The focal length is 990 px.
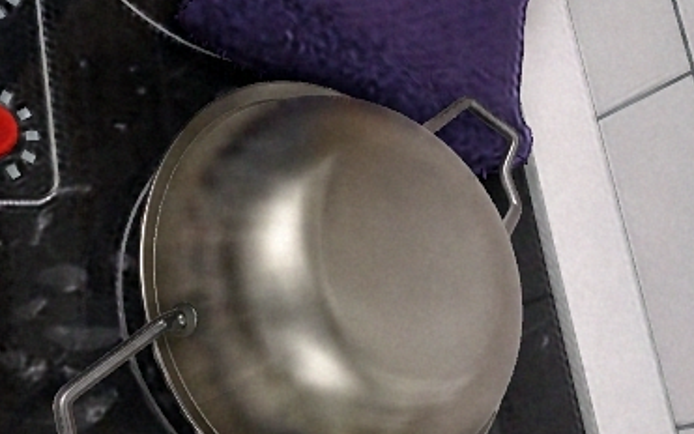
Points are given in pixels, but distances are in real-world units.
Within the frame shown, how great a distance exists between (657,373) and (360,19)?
0.465 ft

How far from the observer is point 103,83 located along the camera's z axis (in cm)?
21.8

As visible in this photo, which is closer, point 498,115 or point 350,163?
point 350,163

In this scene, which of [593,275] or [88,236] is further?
[593,275]

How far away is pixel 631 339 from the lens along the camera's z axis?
30.1 cm

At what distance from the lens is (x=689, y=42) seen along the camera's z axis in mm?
299

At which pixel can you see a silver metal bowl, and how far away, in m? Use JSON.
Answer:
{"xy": [335, 318], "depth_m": 0.184}

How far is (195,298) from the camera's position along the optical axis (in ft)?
0.61

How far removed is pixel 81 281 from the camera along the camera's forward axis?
0.20 m

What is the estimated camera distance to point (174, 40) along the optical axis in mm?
233

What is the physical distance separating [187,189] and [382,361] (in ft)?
0.17

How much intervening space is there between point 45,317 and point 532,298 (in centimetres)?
13.8

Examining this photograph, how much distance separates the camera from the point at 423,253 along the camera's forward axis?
0.20 metres

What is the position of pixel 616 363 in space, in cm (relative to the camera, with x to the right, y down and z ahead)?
(7.8, 4.3, 29.4)

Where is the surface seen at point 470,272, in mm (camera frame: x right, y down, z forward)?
(25, 11, 207)

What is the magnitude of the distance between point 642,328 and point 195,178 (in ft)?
0.55

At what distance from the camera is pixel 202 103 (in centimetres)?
23.2

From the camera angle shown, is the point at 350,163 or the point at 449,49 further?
the point at 449,49
